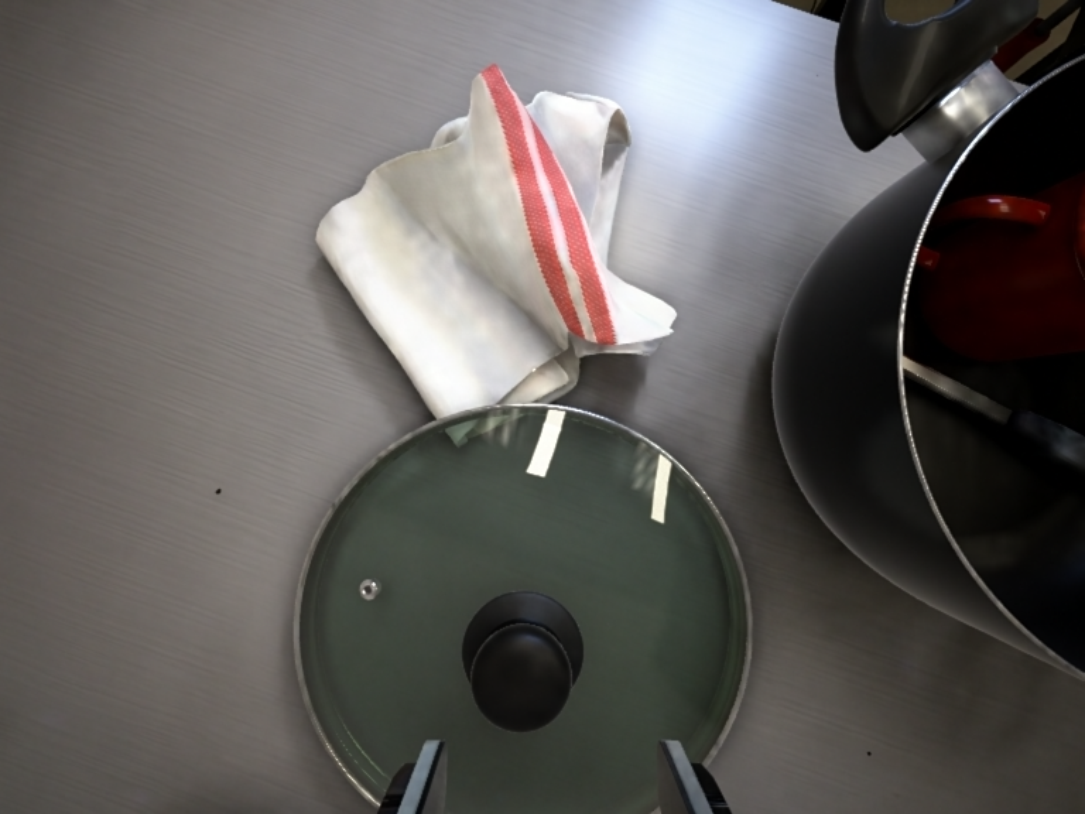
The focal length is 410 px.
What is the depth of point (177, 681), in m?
0.239
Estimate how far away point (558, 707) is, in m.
0.176
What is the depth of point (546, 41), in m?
0.254
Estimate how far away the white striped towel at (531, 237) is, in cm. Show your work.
Actual size ≈ 16.8 cm
Edges: (382, 340), (623, 174)
Size in the image = sqrt((623 - 382)^2 + (340 - 174)^2) = 293 px
Distance = focal length * actual size / size in the image = 410 * 16.8 / 293 = 23.5 cm
